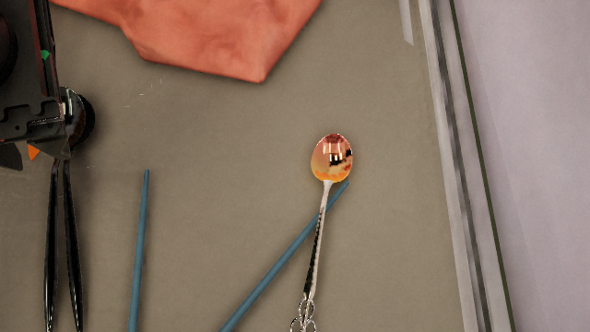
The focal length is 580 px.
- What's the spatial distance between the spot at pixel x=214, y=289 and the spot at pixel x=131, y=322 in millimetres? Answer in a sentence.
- It's about 59 mm.
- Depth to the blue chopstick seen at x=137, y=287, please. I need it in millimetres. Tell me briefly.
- Somewhere near 402 mm.
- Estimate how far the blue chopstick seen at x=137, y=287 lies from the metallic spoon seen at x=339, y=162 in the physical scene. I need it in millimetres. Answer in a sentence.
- That's roughly 177 mm.
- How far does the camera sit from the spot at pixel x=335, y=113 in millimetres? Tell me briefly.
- Depth: 487 mm.
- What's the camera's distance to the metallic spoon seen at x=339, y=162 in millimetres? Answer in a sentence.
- The camera is 457 mm from the metallic spoon seen at x=339, y=162.
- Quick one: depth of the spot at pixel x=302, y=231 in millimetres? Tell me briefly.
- Roughly 423 mm.
